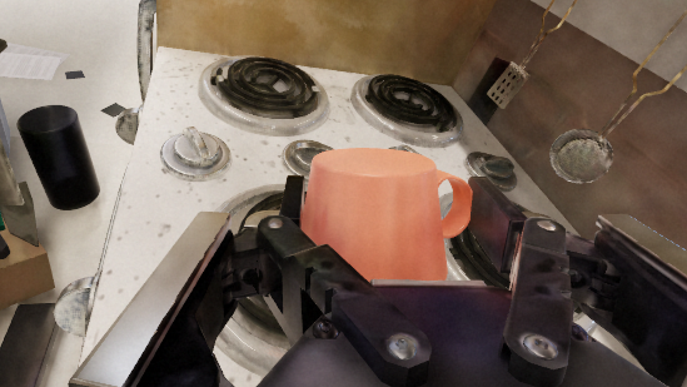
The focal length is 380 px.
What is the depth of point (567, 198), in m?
0.36
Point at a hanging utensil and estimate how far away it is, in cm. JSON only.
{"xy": [591, 154], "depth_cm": 28.7}
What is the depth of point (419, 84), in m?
0.47
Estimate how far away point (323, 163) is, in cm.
13.2
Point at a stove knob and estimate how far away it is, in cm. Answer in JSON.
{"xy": [197, 153], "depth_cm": 28.3}
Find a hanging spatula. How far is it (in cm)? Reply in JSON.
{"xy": [516, 70], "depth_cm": 35.6}
